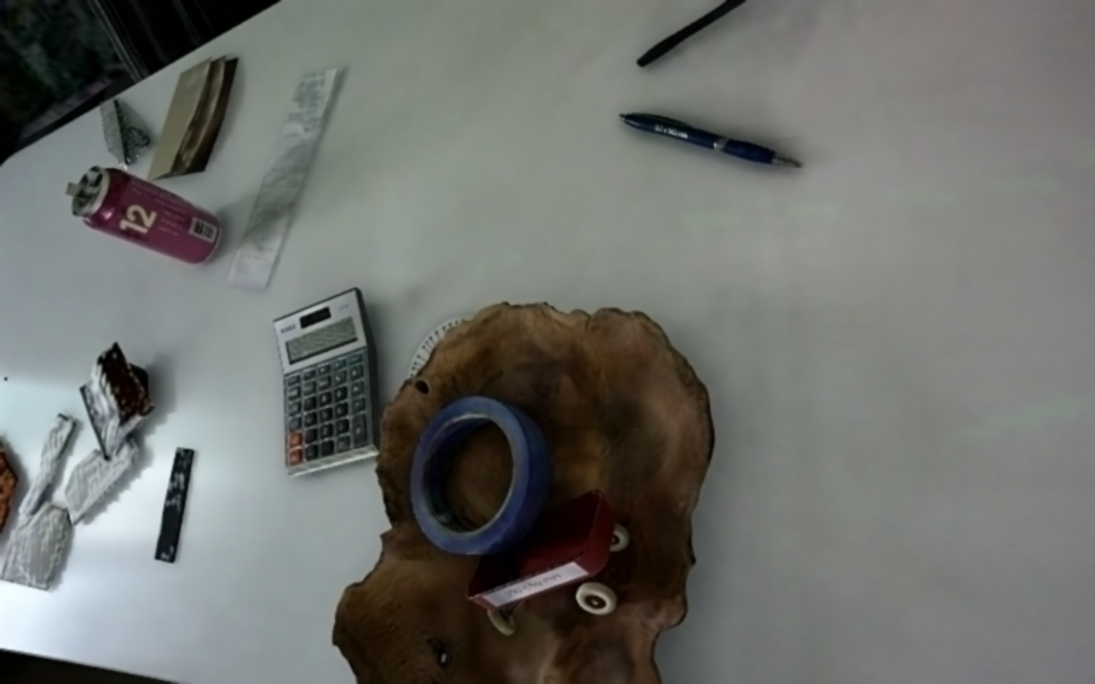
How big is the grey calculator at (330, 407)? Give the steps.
Real size ~ 14.3 cm
Opposite edges: (322, 300), (335, 465)
Apparent size = sqrt((335 - 322)**2 + (465 - 300)**2) = 166 px
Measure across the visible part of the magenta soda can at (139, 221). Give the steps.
Real size ~ 6.5 cm
Opposite edges: (130, 243), (155, 185)
Apparent size = sqrt((155 - 130)**2 + (243 - 185)**2) = 63 px
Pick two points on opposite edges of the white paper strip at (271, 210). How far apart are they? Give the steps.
Real size ~ 25.2 cm
Opposite edges: (244, 287), (321, 71)
Apparent size = sqrt((321 - 244)**2 + (287 - 71)**2) = 229 px
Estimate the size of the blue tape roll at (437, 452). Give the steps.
Real size ~ 9.5 cm
Opposite edges: (481, 396), (481, 554)
Apparent size = 554 - 396 = 158 px
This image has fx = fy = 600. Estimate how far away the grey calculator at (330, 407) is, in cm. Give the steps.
Depth = focal length * real size / apparent size = 600 * 14.3 / 166 = 51.7 cm
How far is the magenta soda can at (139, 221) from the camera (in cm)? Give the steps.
Depth = focal length * real size / apparent size = 600 * 6.5 / 63 = 61.9 cm
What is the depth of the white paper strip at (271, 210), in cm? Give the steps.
Depth = focal length * real size / apparent size = 600 * 25.2 / 229 = 66.0 cm
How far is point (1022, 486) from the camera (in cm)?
29.2
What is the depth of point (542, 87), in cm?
50.6
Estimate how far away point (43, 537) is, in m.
0.685
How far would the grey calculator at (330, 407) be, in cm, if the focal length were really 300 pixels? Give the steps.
Depth = focal length * real size / apparent size = 300 * 14.3 / 166 = 25.8 cm
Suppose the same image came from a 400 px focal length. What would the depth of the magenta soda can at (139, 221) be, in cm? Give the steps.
Depth = focal length * real size / apparent size = 400 * 6.5 / 63 = 41.3 cm
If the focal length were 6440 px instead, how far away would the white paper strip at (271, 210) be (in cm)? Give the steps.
Depth = focal length * real size / apparent size = 6440 * 25.2 / 229 = 708.7 cm
